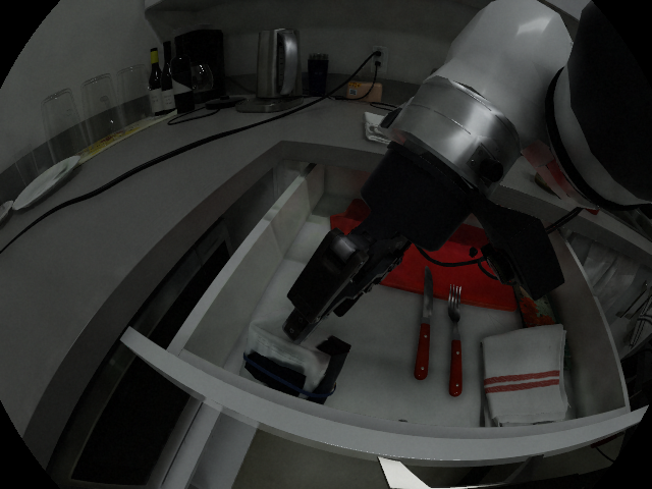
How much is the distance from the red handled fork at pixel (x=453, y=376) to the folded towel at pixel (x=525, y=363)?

12.2 centimetres

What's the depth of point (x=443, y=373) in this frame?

29.1 centimetres

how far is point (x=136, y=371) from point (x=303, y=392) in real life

24.3 centimetres

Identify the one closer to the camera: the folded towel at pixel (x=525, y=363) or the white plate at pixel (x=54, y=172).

the folded towel

